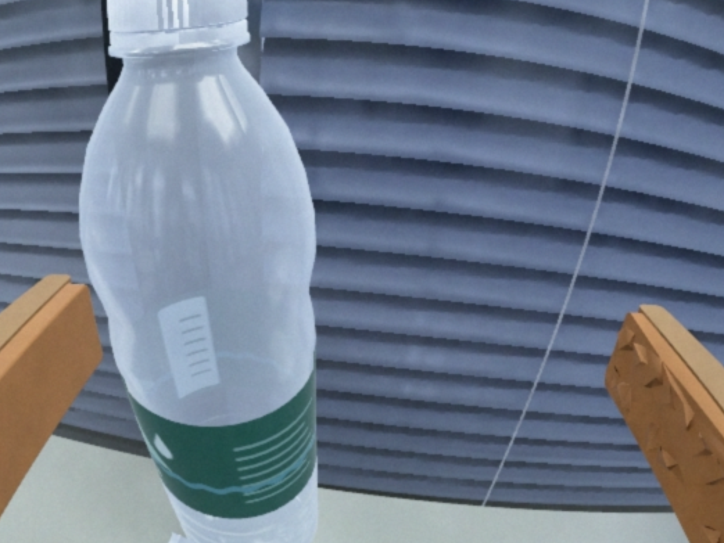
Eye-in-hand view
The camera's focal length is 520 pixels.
Q1. What's the distance to the clear plastic water bottle at pixel <225, 374> from the camera position?
A1. Approx. 124 millimeters

Q2. Taking the white bottle cap at pixel <153, 9> as the closer one, how much farther is point <142, 460>?
A2. Approx. 157 millimeters

Q3. What is the depth separation between point <246, 455> and point <565, 531>, the farther of the two?
A3. Approx. 84 millimeters

Q4. Can you estimate how far point <691, 538> is from point <599, 522>?
A4. Approx. 230 millimeters

Q5. How far off is point <683, 503> from whoever took this picture?
A5. Approx. 46 millimeters

Q6. Compared with point <599, 522>, is point <691, 538> farther from the camera? Reply YES or NO.
A6. NO

